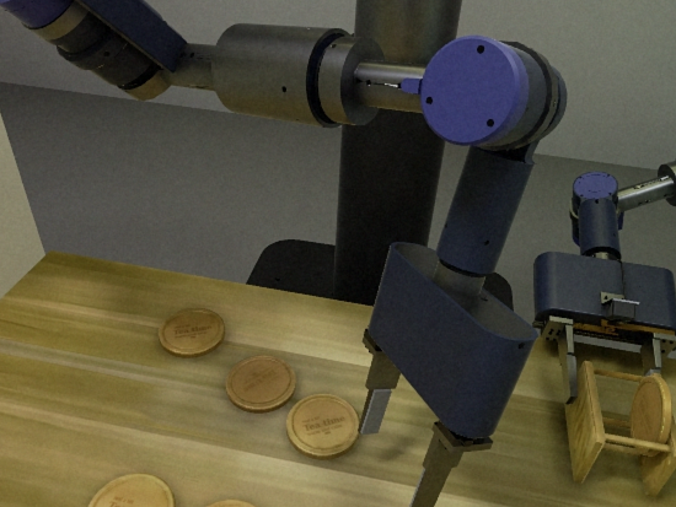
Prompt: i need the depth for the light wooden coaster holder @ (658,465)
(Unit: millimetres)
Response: 559

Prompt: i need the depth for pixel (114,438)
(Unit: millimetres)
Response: 601

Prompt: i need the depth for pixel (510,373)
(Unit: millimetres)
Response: 404

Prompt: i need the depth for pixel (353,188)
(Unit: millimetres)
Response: 918

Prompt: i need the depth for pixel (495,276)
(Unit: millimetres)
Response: 1366

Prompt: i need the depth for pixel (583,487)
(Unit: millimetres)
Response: 579

